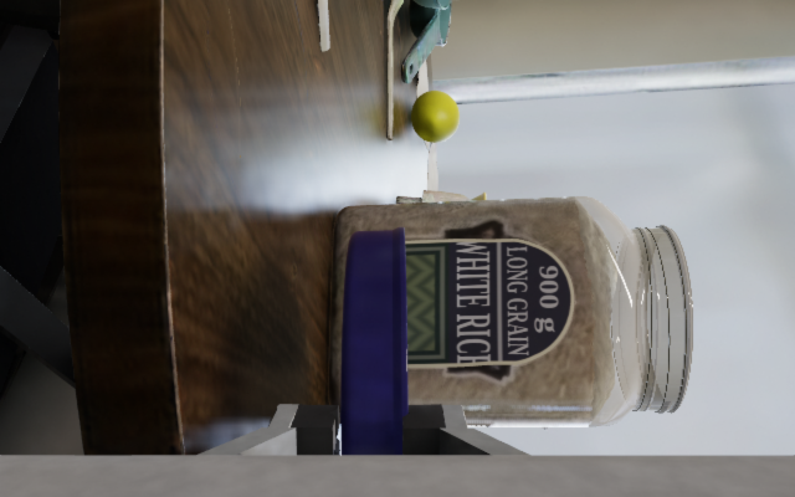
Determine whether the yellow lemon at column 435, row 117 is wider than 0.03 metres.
yes
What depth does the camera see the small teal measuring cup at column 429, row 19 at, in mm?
~601 millimetres
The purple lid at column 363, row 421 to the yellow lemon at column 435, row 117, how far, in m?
~0.46 metres
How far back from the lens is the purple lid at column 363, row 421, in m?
~0.16 metres
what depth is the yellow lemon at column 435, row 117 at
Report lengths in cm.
~59 centimetres
